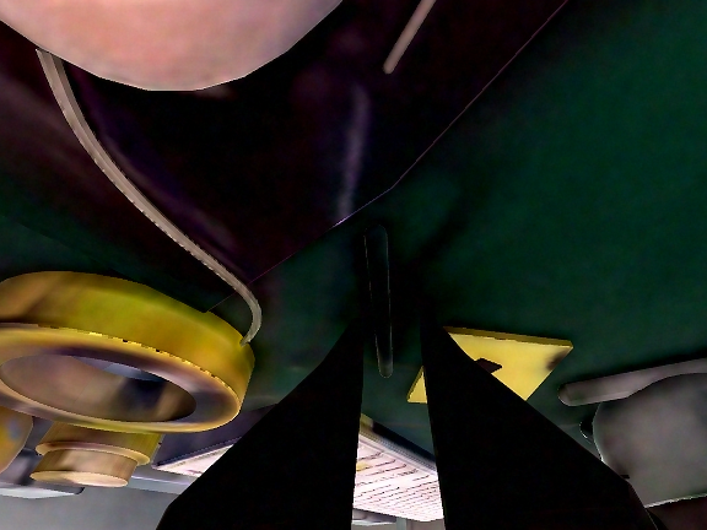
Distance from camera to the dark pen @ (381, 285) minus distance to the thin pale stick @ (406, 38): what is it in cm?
about 4.5 cm
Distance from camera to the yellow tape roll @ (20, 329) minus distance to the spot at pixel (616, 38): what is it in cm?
about 5.0 cm
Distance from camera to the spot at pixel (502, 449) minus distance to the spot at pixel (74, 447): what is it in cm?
about -12.4 cm
